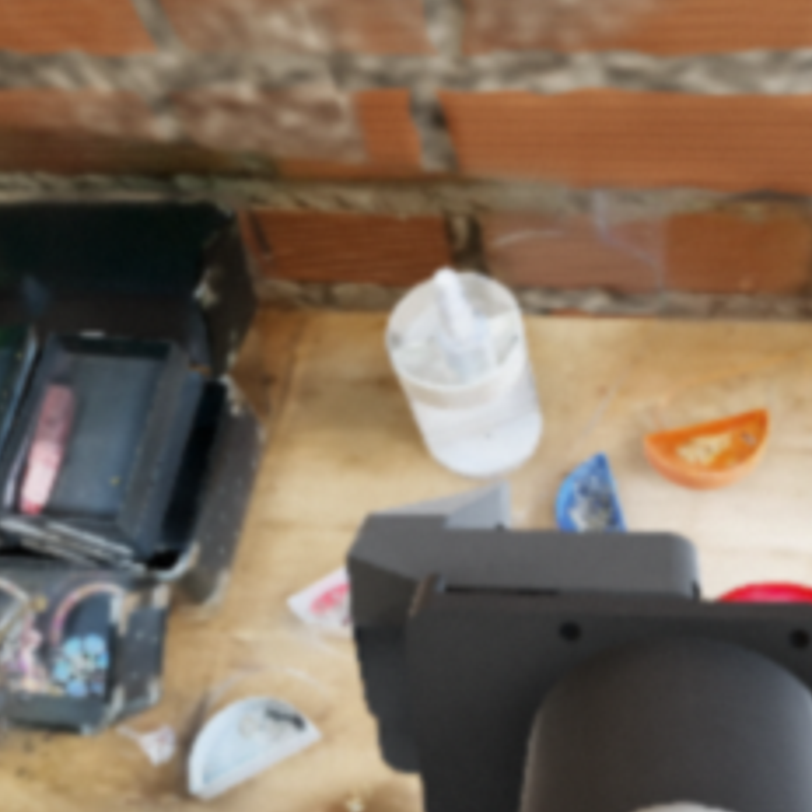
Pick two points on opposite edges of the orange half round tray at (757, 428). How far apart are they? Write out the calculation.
Real span ≈ 9.5 cm
Edge pixels: (654, 468), (766, 442)
Span in the image = √((766 - 654)² + (468 - 442)²) = 115 px
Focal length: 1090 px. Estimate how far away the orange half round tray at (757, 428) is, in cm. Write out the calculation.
Distance = focal length × real span / span in the image = 1090 × 9.5 / 115 = 90.0 cm
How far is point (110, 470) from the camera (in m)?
0.82
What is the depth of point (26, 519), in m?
0.77
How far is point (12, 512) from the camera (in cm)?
80.5
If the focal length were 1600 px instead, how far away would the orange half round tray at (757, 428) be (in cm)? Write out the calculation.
Distance = focal length × real span / span in the image = 1600 × 9.5 / 115 = 132.2 cm
